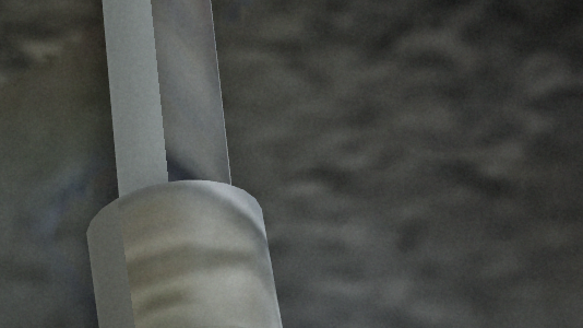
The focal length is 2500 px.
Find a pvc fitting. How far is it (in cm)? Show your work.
Location: (164, 268)
Endpoints: (95, 297), (272, 274)
Size in pixels = sqrt((272 - 95)**2 + (297 - 274)**2) = 178 px
True size ~ 3.9 cm
Depth = focal length * true size / size in pixels = 2500 * 3.9 / 178 = 54.8 cm
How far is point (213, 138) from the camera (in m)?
0.568
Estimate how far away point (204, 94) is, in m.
0.572
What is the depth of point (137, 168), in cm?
56.2
